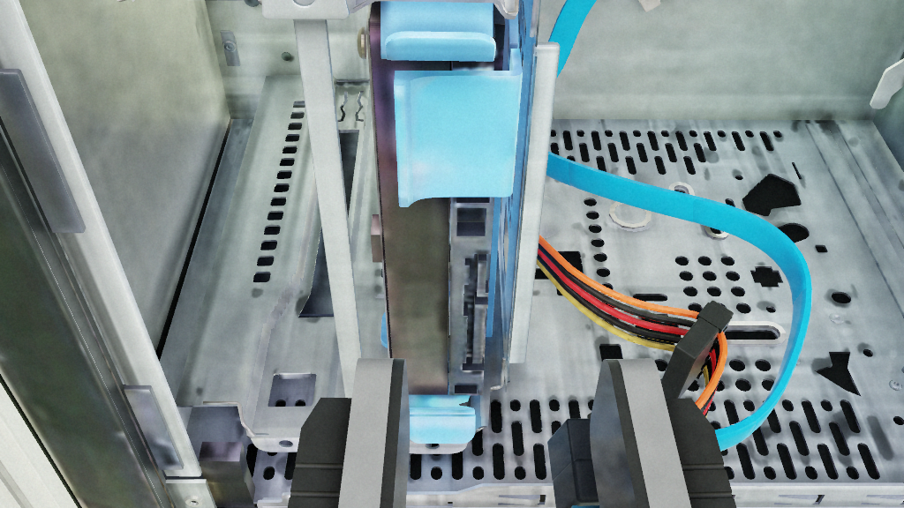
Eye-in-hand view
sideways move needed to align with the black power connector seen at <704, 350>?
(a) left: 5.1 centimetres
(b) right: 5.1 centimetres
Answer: (b) right: 5.1 centimetres
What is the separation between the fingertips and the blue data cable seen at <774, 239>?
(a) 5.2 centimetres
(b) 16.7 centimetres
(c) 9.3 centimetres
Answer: (c) 9.3 centimetres
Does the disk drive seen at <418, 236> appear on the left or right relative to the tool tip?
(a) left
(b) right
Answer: (a) left
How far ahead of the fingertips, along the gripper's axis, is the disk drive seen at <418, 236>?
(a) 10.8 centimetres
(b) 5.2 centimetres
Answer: (b) 5.2 centimetres
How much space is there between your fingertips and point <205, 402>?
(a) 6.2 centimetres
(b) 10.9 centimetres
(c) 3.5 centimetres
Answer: (b) 10.9 centimetres
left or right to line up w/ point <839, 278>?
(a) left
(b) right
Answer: (b) right
